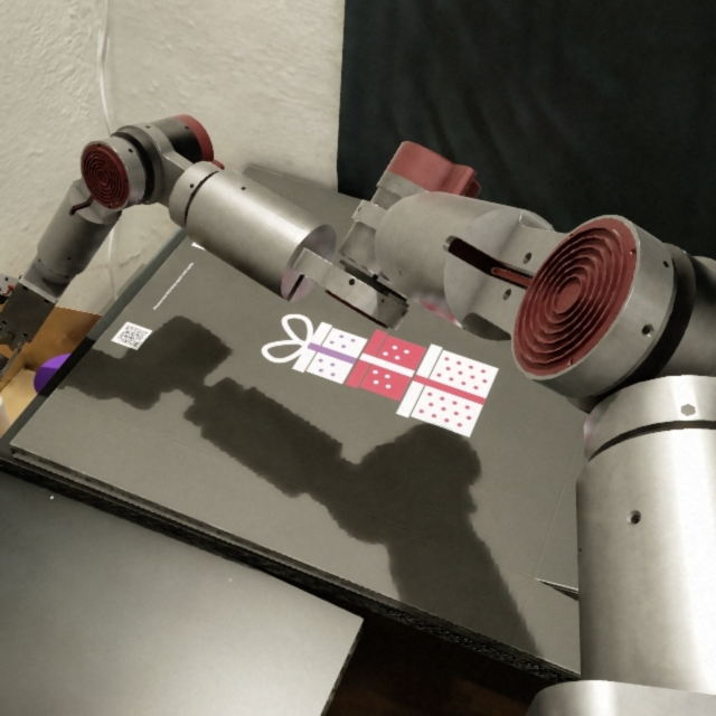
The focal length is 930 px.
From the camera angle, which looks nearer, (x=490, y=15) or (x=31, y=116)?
(x=490, y=15)

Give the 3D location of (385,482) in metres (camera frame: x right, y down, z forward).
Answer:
(0.027, 0.122, 0.909)

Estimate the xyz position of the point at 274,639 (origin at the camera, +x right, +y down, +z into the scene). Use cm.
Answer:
(-7.4, 25.0, 82.7)

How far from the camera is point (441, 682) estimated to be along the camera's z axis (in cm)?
107.5

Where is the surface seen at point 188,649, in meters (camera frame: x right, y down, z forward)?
(-0.148, 0.255, 0.816)

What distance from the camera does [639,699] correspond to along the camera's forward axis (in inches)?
11.98

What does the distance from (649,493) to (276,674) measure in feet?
1.64

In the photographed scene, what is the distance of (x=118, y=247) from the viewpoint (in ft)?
4.66

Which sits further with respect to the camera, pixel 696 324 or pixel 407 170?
pixel 407 170

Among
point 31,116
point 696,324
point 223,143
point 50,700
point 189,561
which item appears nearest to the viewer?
point 696,324

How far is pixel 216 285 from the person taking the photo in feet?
3.55

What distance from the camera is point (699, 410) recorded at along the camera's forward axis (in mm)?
420

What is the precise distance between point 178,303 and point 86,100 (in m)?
0.35

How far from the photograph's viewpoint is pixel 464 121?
1078 mm

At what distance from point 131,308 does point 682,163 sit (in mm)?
626

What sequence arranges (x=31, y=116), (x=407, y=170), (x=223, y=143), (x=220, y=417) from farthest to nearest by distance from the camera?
(x=223, y=143)
(x=31, y=116)
(x=220, y=417)
(x=407, y=170)

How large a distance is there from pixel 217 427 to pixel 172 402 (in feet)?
0.19

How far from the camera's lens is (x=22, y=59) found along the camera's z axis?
1076 mm

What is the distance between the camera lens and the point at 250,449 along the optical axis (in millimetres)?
927

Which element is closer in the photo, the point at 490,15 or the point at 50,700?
the point at 50,700

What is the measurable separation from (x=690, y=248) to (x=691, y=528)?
76.5 centimetres

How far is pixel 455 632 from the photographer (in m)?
0.82

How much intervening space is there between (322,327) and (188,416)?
0.623ft
